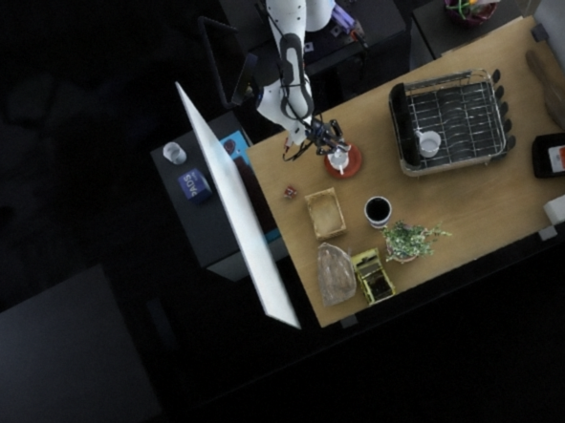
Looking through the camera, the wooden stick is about seven feet away.
